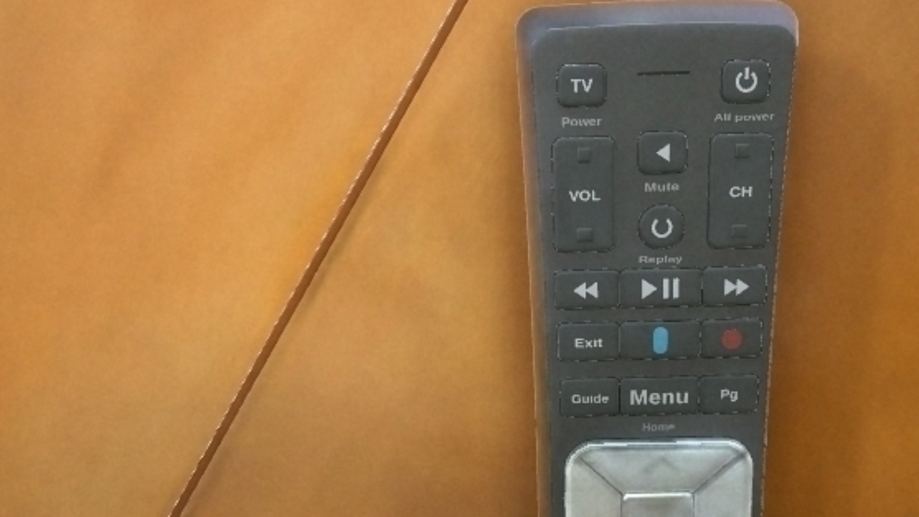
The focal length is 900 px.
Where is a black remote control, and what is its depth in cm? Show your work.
Location: (621, 210)
Edges: (534, 400), (768, 400)
Apparent size = 768 - 534 = 234 px
True size ≈ 4.1 cm
Depth = focal length · true size / apparent size = 900 · 4.1 / 234 = 15.8 cm
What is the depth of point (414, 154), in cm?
17.4
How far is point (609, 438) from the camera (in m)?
0.16
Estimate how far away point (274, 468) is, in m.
0.19
